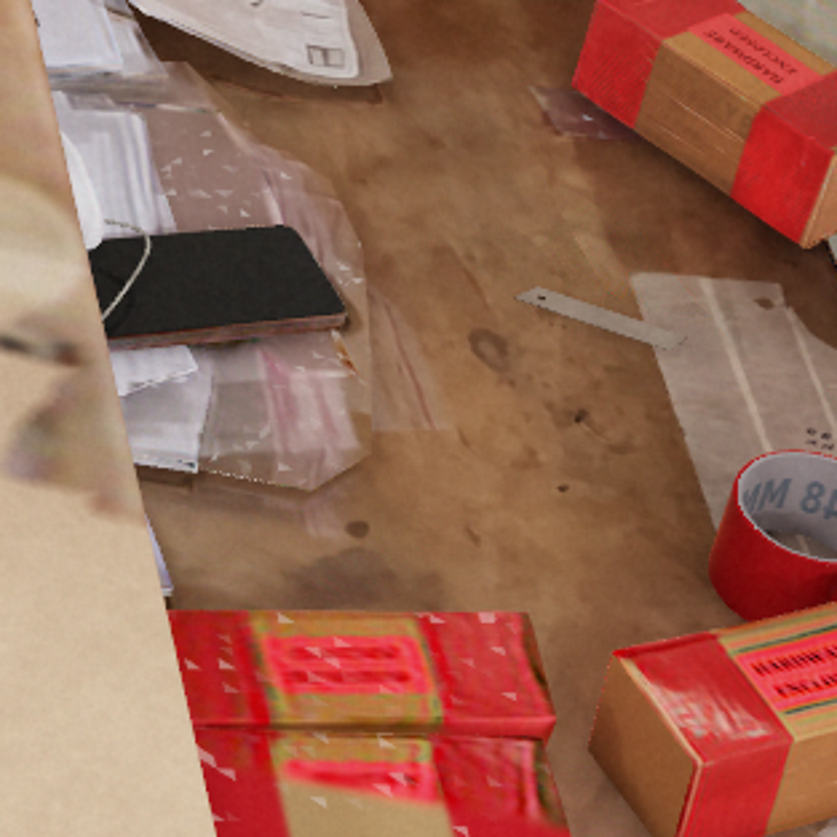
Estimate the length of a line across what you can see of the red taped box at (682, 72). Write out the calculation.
Real span ≈ 9.8 cm
Edges: (641, 136), (730, 0)
Span in the image = √((730 − 641)² + (136 − 0)²) = 163 px
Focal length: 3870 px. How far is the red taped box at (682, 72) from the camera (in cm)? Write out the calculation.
Distance = focal length × real span / span in the image = 3870 × 9.8 / 163 = 232.7 cm
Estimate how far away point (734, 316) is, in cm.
218.5
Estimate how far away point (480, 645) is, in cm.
183.5
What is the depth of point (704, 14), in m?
2.285
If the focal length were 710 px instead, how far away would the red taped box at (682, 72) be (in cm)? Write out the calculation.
Distance = focal length × real span / span in the image = 710 × 9.8 / 163 = 42.7 cm
